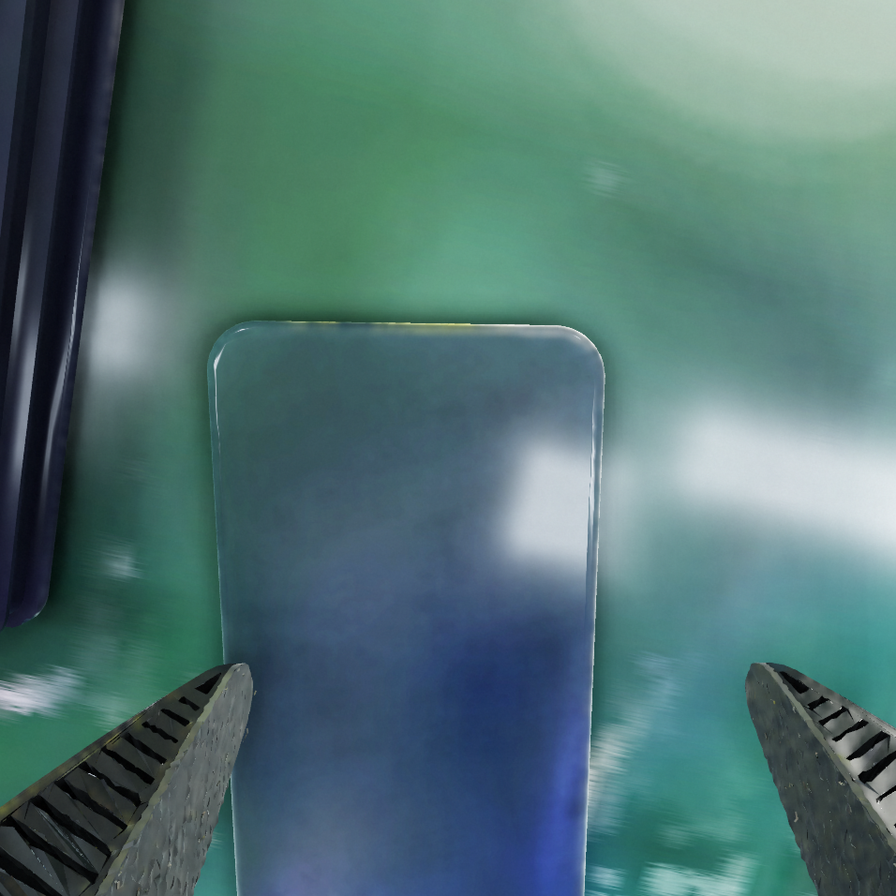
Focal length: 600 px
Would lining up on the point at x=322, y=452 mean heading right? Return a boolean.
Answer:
False
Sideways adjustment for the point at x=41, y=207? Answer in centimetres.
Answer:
Left by 8.0 cm.
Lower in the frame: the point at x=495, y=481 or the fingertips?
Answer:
The fingertips.
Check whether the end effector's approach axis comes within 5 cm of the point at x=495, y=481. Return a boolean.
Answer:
True
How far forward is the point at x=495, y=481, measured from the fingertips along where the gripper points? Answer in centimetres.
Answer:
0.6 cm.
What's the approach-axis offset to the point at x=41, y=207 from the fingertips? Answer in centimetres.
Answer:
2.0 cm.
